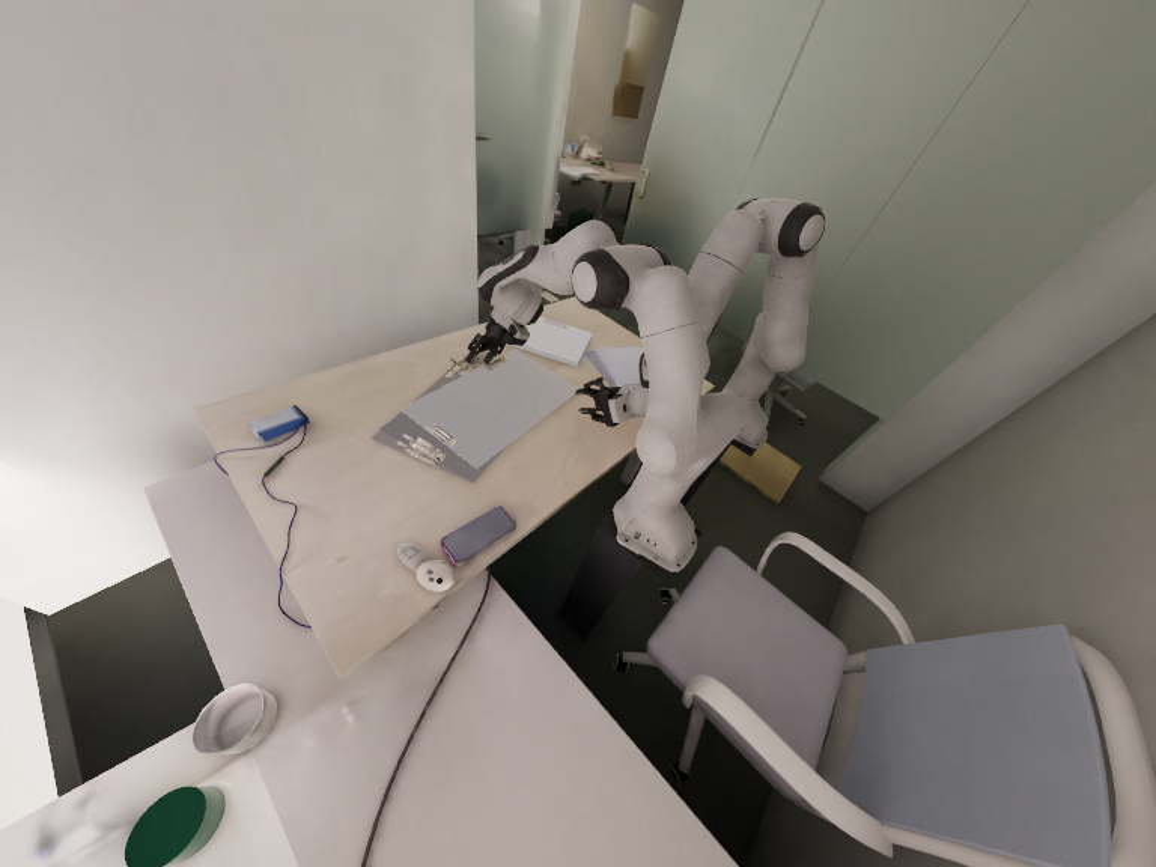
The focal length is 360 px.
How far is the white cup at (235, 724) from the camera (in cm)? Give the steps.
True size ≈ 10.0 cm
Edges: (211, 700), (254, 743)
Size in the image = √((254 - 211)² + (743 - 700)²) = 61 px
Distance from the camera = focal length · true size / size in the image = 360 · 10.0 / 61 = 59.0 cm
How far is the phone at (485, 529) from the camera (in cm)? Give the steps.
True size ≈ 15.9 cm
Edges: (447, 554), (508, 515)
Size in the image = √((508 - 447)² + (554 - 515)²) = 72 px
Distance from the camera = focal length · true size / size in the image = 360 · 15.9 / 72 = 79.5 cm
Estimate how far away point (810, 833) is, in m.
0.966
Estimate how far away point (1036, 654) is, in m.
0.734
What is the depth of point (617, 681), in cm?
133.2
